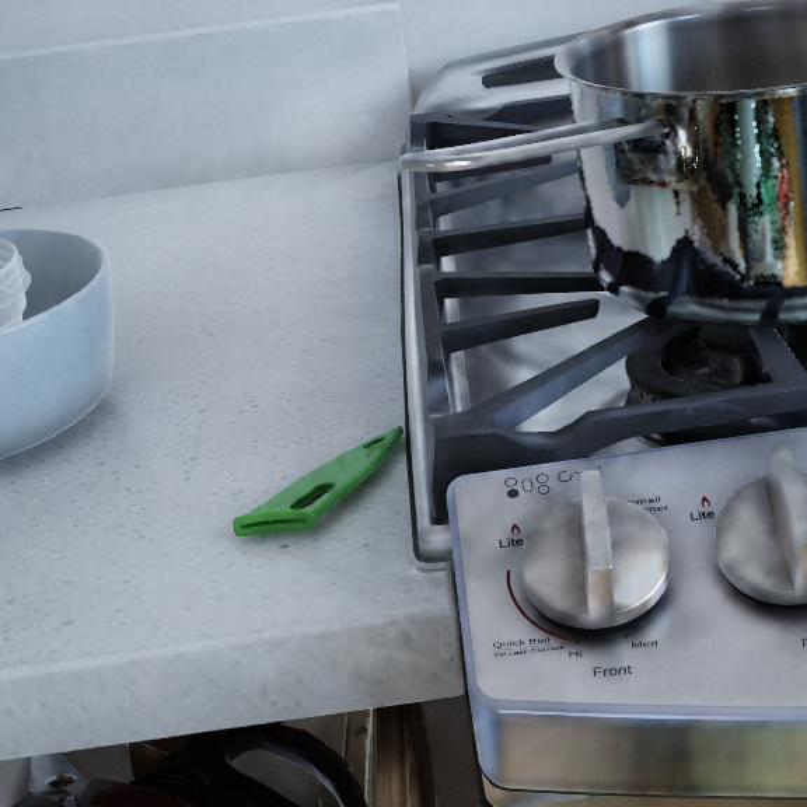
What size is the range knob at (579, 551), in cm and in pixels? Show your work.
Physical size ≈ 5.3 cm
Edge pixels: (539, 519), (653, 610)
Size in the image = √((653 - 539)² + (610 - 519)²) = 146 px
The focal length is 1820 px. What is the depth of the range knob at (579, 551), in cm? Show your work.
Depth = focal length × physical size / size in the image = 1820 × 5.3 / 146 = 66.1 cm
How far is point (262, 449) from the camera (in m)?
0.819
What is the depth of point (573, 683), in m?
0.614
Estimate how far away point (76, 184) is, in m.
1.230
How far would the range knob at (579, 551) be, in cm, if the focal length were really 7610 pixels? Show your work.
Depth = focal length × physical size / size in the image = 7610 × 5.3 / 146 = 276.3 cm
